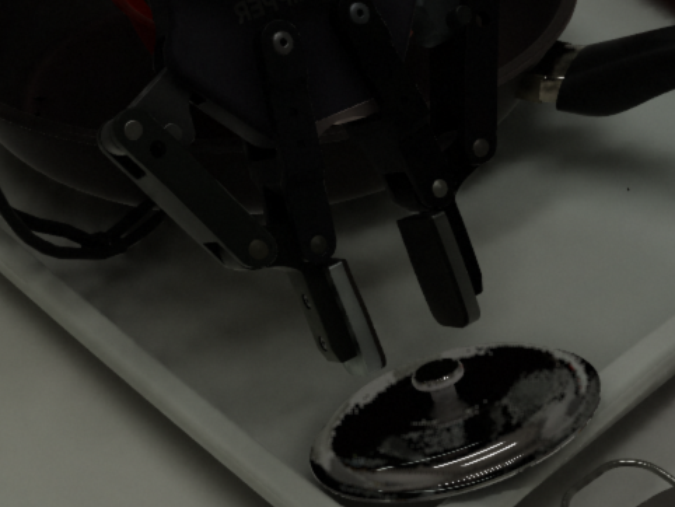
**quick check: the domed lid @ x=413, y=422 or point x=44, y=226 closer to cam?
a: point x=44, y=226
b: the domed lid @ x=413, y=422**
b

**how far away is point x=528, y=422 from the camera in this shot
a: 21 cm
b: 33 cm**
b

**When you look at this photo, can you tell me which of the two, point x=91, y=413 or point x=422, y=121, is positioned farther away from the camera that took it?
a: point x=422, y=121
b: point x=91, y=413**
b

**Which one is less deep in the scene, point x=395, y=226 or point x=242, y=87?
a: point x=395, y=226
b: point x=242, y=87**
b

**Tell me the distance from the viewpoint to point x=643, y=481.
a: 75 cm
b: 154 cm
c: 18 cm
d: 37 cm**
d

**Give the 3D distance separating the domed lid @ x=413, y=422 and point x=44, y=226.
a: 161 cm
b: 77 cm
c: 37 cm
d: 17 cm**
d

